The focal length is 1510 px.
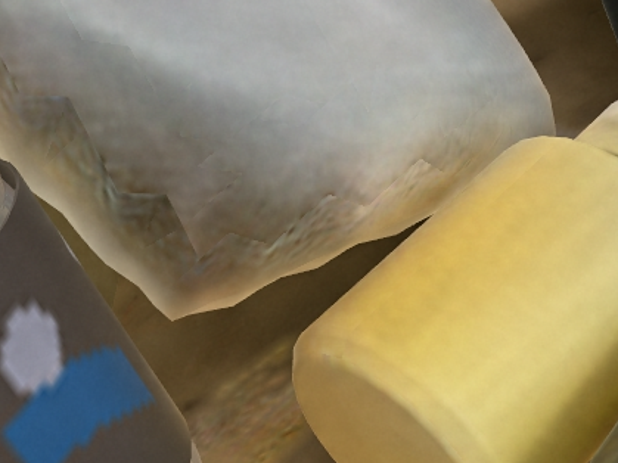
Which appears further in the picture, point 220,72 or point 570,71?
point 570,71

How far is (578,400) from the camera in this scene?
0.575 ft

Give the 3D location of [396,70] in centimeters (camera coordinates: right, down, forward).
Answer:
(1.1, -2.0, 19.2)

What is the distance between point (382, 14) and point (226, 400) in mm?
84

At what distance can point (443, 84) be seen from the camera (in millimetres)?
198

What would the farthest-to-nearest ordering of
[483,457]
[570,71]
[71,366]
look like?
1. [570,71]
2. [483,457]
3. [71,366]

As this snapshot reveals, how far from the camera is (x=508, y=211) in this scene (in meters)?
0.182

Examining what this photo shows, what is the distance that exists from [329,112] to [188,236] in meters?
0.024

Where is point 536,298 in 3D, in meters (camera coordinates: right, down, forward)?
(0.026, 0.008, 0.175)

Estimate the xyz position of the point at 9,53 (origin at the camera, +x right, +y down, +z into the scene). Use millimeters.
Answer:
(-35, -21, 174)

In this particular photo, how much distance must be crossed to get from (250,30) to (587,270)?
5.0cm

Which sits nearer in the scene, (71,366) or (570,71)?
(71,366)

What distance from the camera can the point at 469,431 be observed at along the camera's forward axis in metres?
0.168

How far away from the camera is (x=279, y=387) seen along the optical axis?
0.248 meters

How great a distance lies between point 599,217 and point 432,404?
3.1 cm

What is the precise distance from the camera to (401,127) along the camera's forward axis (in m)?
0.191

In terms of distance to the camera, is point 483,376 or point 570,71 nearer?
point 483,376

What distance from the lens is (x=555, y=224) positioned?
0.179m

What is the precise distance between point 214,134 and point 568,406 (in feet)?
0.170

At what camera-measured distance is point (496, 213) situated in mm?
182

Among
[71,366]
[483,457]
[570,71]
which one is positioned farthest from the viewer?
[570,71]

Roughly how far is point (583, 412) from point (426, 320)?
22 mm

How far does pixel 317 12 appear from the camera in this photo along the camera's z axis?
188 mm
